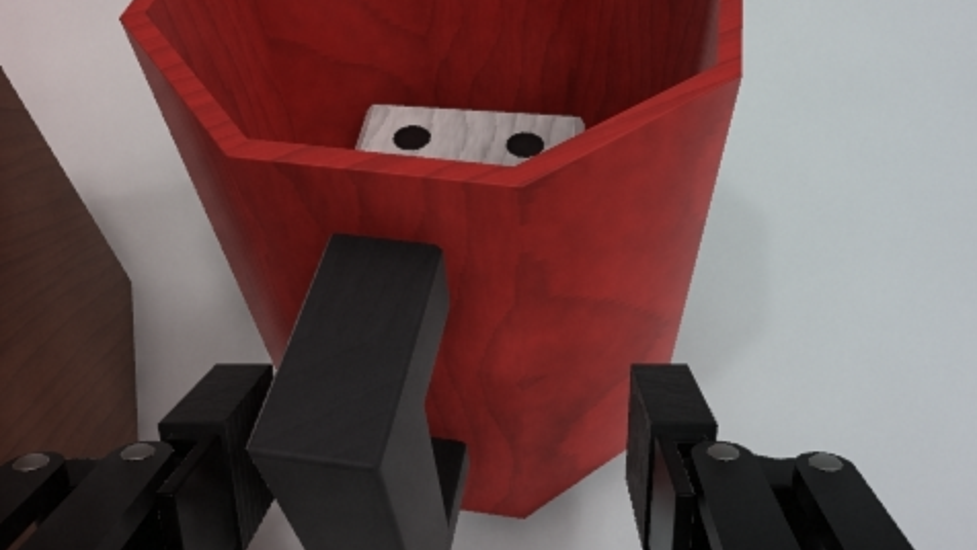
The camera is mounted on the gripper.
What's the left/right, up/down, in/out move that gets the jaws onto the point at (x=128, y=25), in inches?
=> 1.9 left, 2.1 up, 1.0 forward
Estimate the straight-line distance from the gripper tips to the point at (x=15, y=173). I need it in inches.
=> 4.3
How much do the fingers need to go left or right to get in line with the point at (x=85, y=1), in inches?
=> 5.9 left
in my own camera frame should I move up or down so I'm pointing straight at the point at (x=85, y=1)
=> up
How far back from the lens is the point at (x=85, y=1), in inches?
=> 11.7
